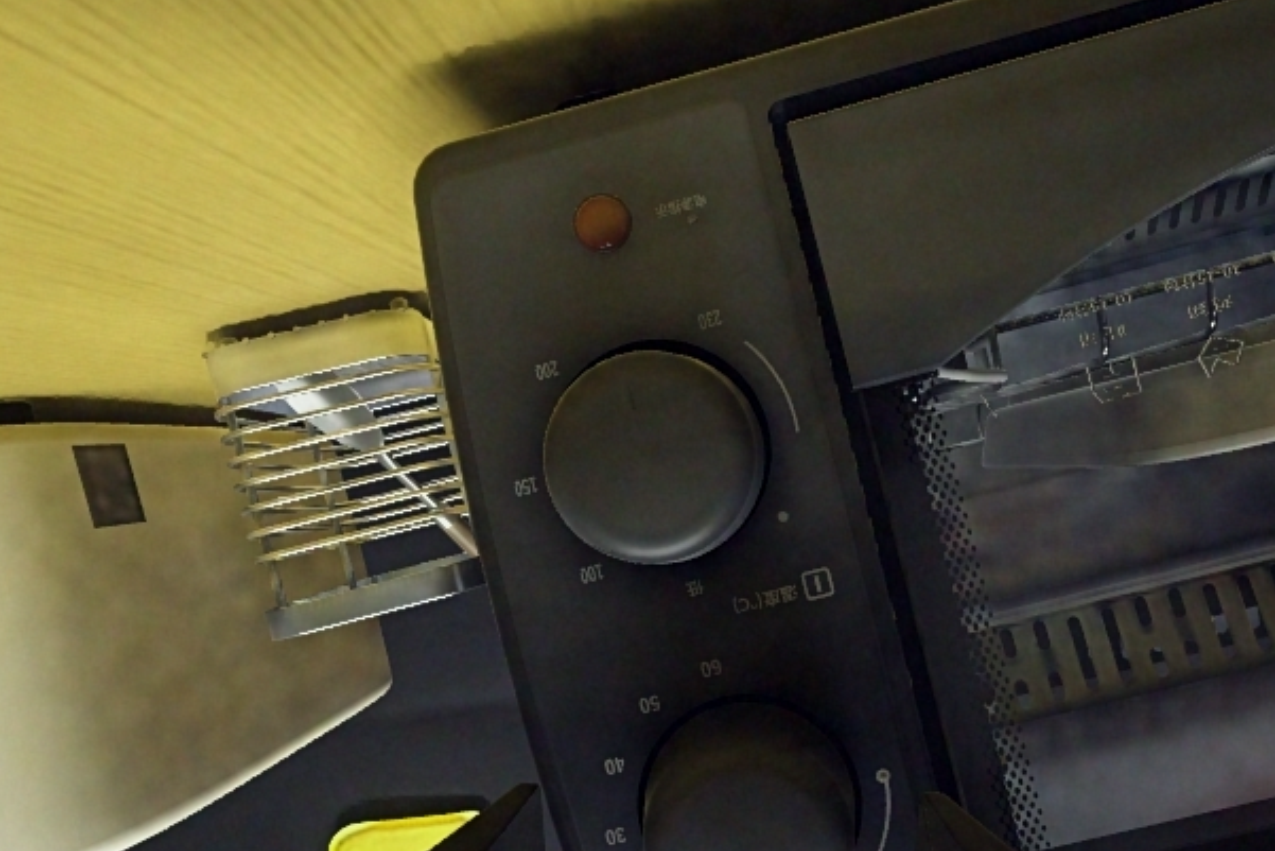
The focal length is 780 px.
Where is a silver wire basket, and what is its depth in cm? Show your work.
Position in the image: (387, 344)
Edge pixels: (313, 324), (379, 613)
Size in pixels = √((379 - 313)² + (613 - 324)²) = 296 px
Physical size ≈ 9.7 cm
Depth = focal length × physical size / size in pixels = 780 × 9.7 / 296 = 25.6 cm
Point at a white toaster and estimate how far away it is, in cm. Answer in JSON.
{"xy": [26, 716], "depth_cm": 26.0}
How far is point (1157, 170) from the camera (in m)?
0.132
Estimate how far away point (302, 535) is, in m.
0.399
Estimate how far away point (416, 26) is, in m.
0.133
